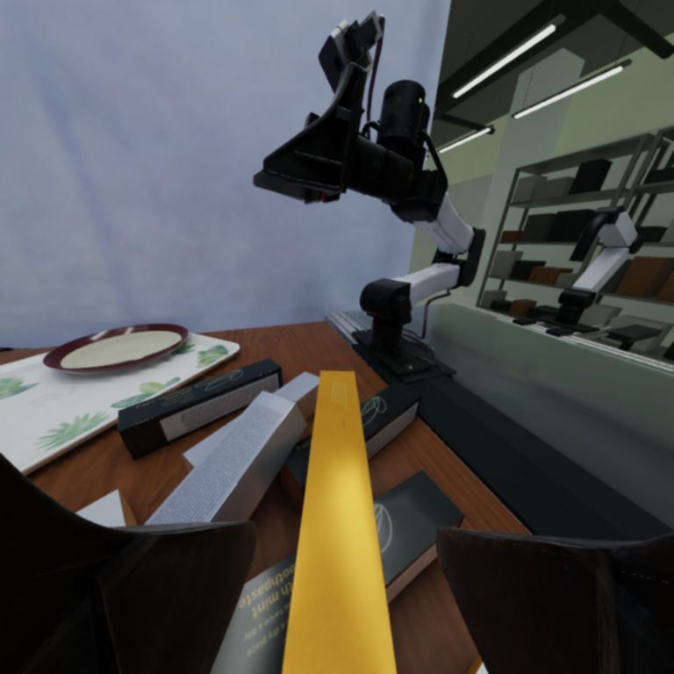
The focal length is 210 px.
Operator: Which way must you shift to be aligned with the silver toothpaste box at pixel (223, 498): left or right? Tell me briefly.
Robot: Left, as far as I can tell.
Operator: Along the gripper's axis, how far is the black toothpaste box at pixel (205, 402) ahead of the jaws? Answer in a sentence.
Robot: I'd say 17.4 cm.
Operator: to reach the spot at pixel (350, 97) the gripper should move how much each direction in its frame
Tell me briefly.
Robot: Roughly 1.2 cm right, 30.0 cm up and 13.7 cm forward.
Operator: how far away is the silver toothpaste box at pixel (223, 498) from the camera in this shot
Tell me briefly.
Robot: 13.8 cm or so.
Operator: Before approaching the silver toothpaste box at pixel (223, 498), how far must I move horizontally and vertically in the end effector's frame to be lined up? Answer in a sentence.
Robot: The alignment correction needed for the silver toothpaste box at pixel (223, 498) in gripper coordinates is 7.5 cm left and 3.2 cm down.
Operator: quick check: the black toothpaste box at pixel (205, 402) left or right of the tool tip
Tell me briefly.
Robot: Hmm, left.
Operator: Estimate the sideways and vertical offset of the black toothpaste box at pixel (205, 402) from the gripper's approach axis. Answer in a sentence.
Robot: To center the black toothpaste box at pixel (205, 402) on the tool axis, the gripper moves 16.2 cm left and 1.5 cm down.
